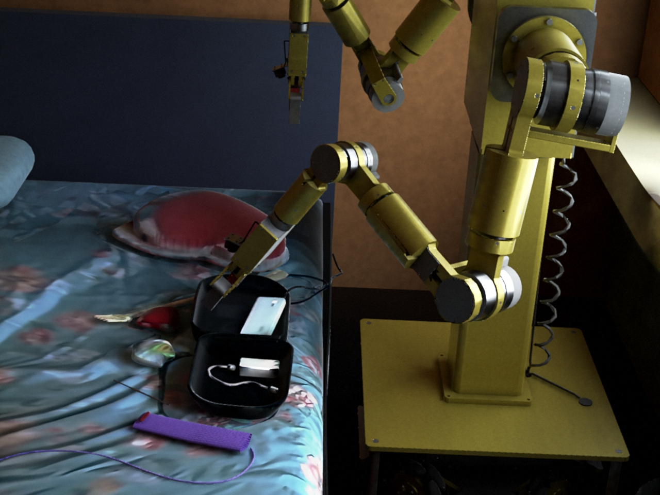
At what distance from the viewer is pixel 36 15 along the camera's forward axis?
302.3 cm

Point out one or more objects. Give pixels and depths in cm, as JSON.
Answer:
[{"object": "white adapter", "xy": [252, 370], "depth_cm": 223.9}, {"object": "cream back scratcher", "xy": [122, 319], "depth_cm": 242.6}, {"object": "dark cable", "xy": [287, 292], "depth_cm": 248.2}, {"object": "white power bank", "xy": [260, 316], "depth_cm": 240.6}, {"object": "small translucent packet", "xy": [146, 357], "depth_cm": 227.4}, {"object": "dark red rounded block", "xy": [153, 319], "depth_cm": 241.3}]

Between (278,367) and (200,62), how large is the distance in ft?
3.671

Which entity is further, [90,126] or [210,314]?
[90,126]

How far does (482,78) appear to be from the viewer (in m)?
2.107

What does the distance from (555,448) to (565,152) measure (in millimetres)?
573

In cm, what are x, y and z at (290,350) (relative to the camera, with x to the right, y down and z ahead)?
(-7.6, 19.7, 227.4)

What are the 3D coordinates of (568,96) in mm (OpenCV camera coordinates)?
(346, -219, 1724)

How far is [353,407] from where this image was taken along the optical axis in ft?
9.453

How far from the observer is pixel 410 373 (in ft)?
8.116

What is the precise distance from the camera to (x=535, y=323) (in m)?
3.315

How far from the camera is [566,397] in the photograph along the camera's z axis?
7.935ft

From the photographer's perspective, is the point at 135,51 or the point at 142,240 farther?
the point at 135,51

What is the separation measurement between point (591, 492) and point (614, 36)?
1.236m

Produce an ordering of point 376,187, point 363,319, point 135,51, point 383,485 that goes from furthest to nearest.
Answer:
point 135,51 > point 363,319 > point 383,485 > point 376,187

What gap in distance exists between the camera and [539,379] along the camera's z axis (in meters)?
2.477

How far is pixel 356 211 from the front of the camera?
3.362 meters

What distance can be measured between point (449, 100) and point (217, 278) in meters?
1.413
